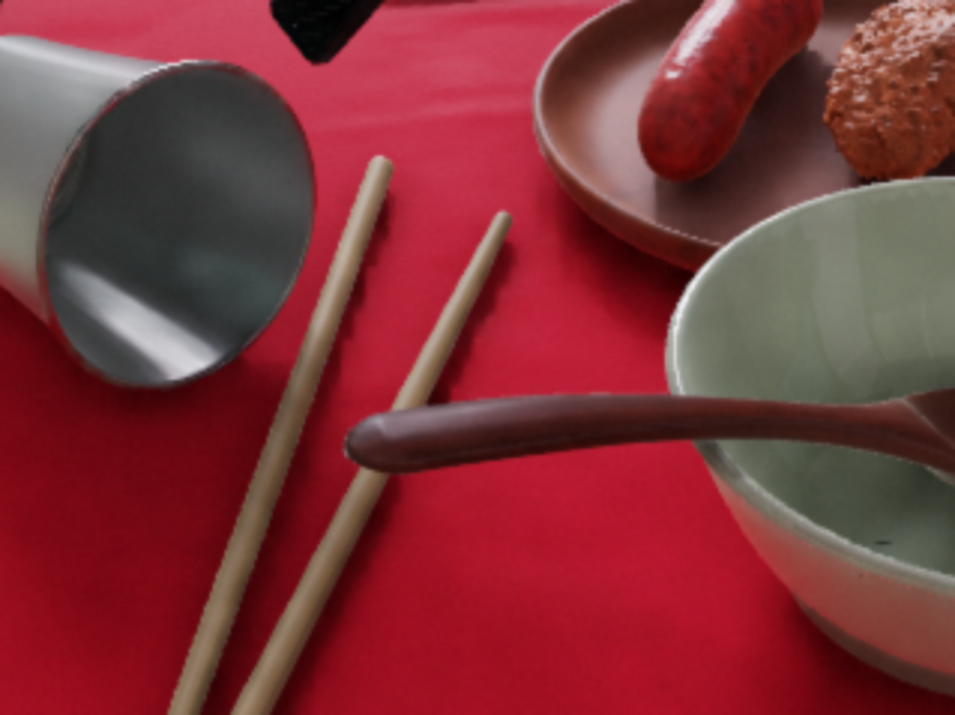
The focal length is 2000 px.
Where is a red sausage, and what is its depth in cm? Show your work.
Location: (722, 52)
Opposite edges: (679, 33), (759, 92)
Span in the image = √((759 − 679)² + (92 − 33)²) = 99 px
Actual span ≈ 2.5 cm
Distance from the camera = focal length × actual span ÷ span in the image = 2000 × 2.5 ÷ 99 = 50.5 cm
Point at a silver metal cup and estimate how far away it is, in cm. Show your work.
Location: (223, 189)
Opposite edges: (15, 298), (227, 63)
Span in the image = √((227 − 15)² + (298 − 63)²) = 316 px
Actual span ≈ 7.1 cm
Distance from the camera = focal length × actual span ÷ span in the image = 2000 × 7.1 ÷ 316 = 44.9 cm
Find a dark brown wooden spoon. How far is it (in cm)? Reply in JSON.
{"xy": [911, 429], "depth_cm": 38.0}
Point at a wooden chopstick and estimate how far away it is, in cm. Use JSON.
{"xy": [354, 234], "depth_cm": 50.3}
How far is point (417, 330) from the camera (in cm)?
48.3
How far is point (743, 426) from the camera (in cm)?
36.2
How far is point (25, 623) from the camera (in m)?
0.41
